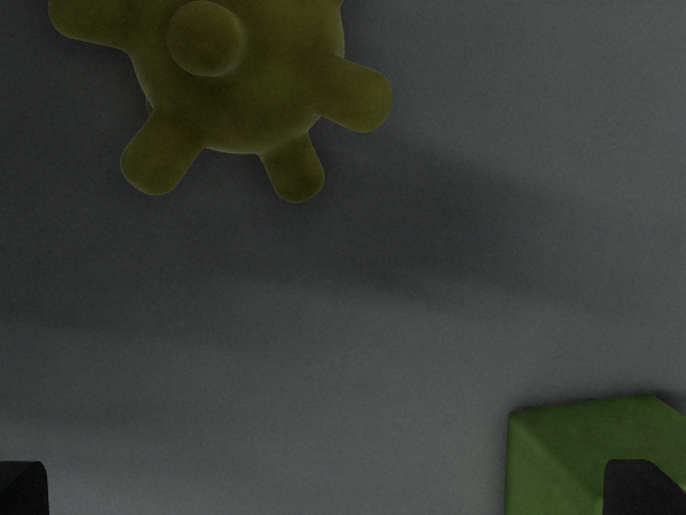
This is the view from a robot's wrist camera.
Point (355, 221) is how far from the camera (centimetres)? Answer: Around 21.6 cm.
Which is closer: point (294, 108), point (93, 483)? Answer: Point (294, 108).
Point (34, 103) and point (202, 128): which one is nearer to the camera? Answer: Point (202, 128).
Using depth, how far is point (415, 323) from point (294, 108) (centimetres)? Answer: Around 9.7 cm.
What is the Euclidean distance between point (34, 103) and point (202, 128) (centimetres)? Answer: Around 6.2 cm.
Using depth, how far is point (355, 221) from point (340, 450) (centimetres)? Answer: Around 7.4 cm.
